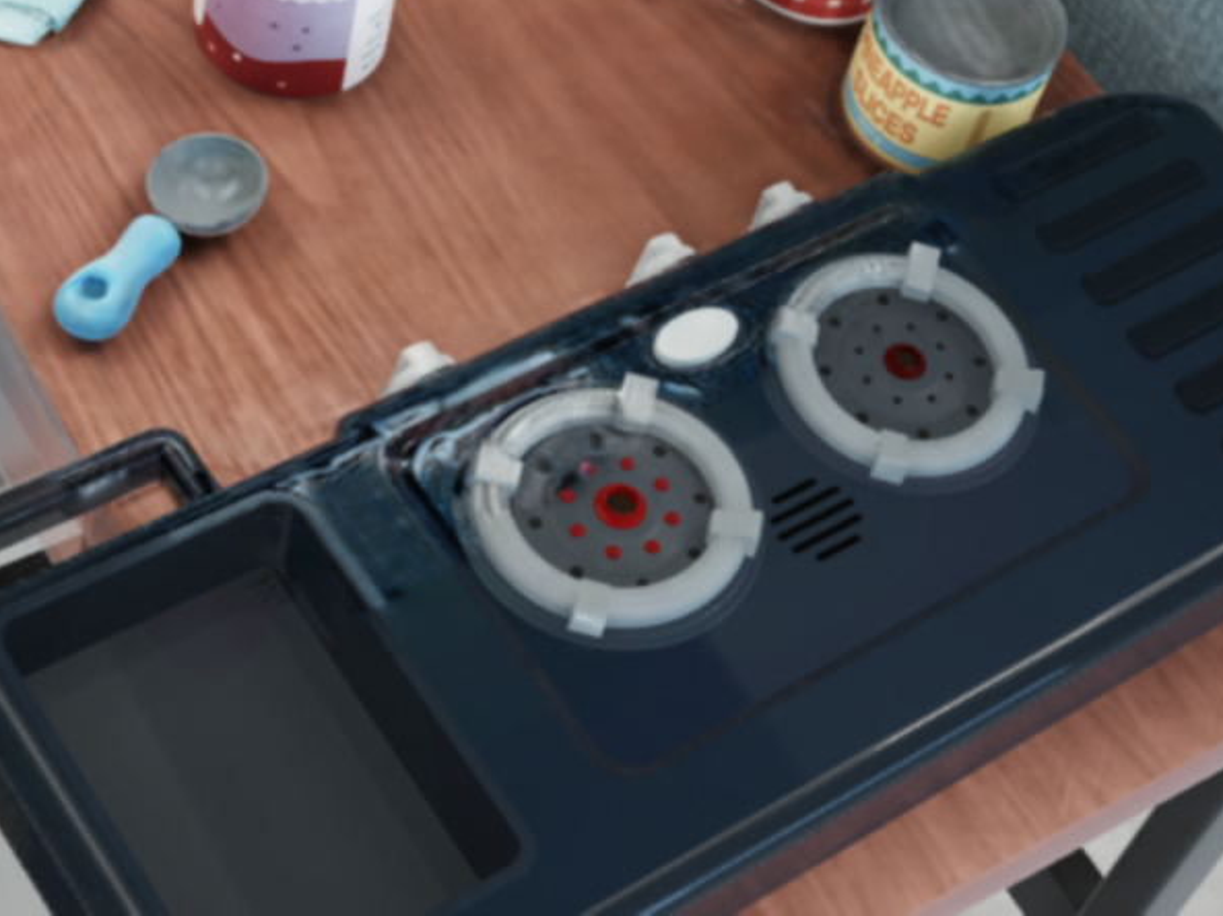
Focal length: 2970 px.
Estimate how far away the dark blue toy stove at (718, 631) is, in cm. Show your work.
True span ≈ 18.4 cm
Opposite edges: (601, 299), (804, 872)
Apparent span = √((804 − 601)² + (872 − 299)²) = 608 px
Distance = focal length × true span / apparent span = 2970 × 18.4 / 608 = 89.9 cm
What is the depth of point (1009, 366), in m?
0.912
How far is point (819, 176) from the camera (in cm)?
100.7
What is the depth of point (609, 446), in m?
0.869
